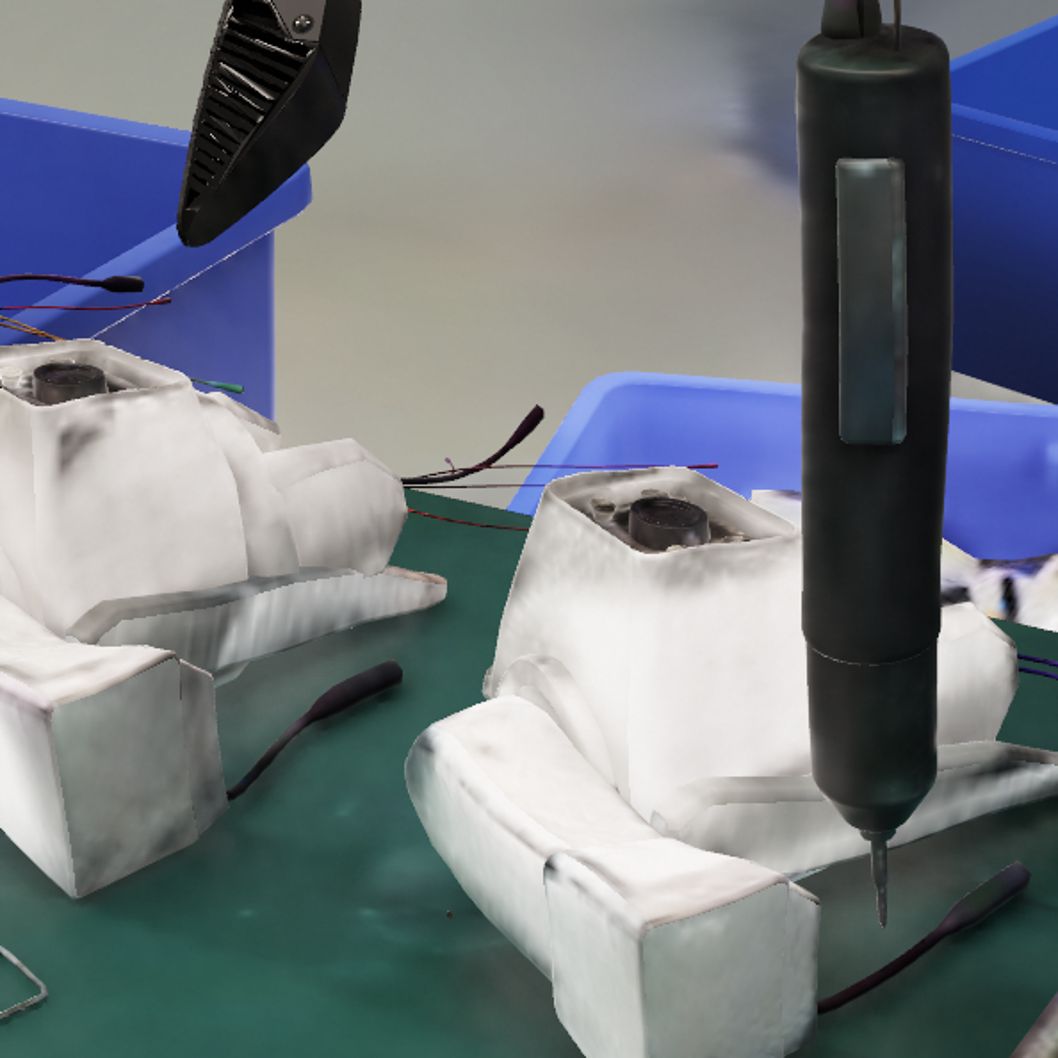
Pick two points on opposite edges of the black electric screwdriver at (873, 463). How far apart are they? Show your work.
Actual span ≈ 3.6 cm
Opposite edges: (801, 464), (947, 462)
Apparent span = √((947 - 801)² + (464 - 462)²) = 146 px
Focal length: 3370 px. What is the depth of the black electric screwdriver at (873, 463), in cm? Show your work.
Distance = focal length × actual span / apparent span = 3370 × 3.6 / 146 = 83.1 cm
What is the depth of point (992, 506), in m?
2.36
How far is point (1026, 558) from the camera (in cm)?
225.5
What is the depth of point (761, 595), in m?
0.92
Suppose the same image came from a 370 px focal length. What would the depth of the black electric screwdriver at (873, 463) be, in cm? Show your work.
Distance = focal length × actual span / apparent span = 370 × 3.6 / 146 = 9.1 cm
